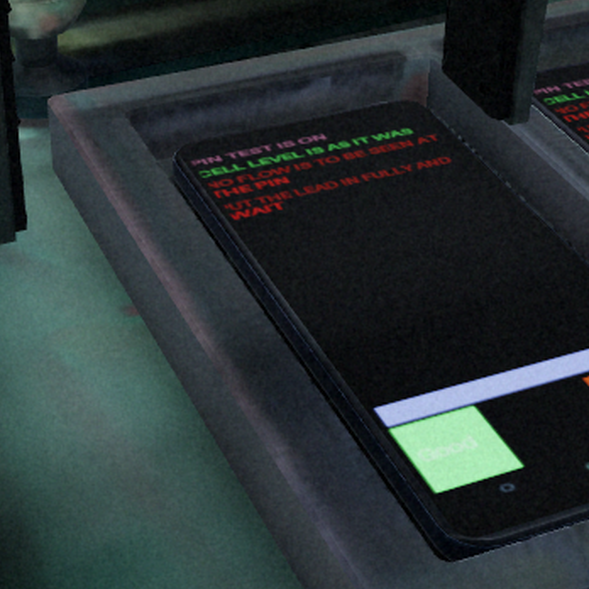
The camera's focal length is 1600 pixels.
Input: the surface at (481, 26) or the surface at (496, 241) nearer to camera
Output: the surface at (481, 26)
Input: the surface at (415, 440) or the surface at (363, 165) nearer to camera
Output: the surface at (415, 440)
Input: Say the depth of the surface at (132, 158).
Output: 39.2 cm
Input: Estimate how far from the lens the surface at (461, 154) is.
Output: 41.0 cm
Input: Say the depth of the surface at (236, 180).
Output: 39.8 cm
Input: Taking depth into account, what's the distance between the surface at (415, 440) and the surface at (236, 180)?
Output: 10.5 cm
